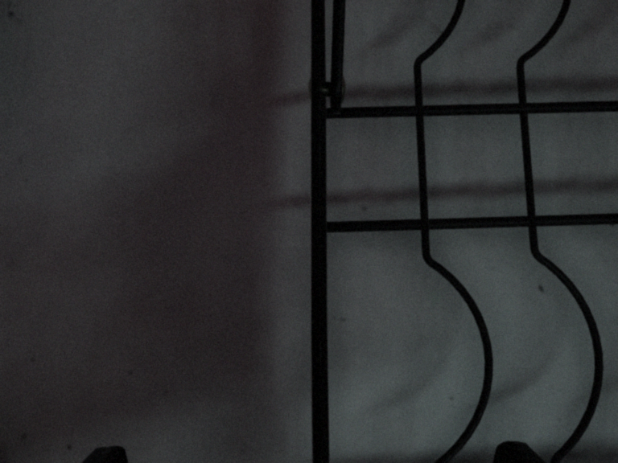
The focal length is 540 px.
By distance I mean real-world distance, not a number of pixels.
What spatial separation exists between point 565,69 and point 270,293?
138 mm

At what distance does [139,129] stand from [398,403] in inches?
5.27

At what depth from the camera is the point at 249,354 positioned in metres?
0.19

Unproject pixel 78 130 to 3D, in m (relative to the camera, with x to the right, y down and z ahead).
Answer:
(-0.084, -0.037, 0.198)

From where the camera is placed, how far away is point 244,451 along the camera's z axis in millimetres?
181

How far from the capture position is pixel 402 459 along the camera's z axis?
18.2 cm

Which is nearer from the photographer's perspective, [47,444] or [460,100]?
[47,444]

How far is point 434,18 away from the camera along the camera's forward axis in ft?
0.68

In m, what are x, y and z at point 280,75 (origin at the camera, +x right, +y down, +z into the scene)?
(-0.011, -0.058, 0.203)

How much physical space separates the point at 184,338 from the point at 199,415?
26mm

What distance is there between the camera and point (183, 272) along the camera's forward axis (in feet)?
0.62

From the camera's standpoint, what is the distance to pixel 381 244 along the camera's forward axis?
0.633 ft

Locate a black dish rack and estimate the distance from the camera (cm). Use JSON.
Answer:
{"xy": [319, 412], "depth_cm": 11.2}

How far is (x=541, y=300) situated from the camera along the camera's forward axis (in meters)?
0.19

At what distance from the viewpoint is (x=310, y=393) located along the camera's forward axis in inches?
7.27

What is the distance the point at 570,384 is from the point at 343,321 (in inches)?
3.18
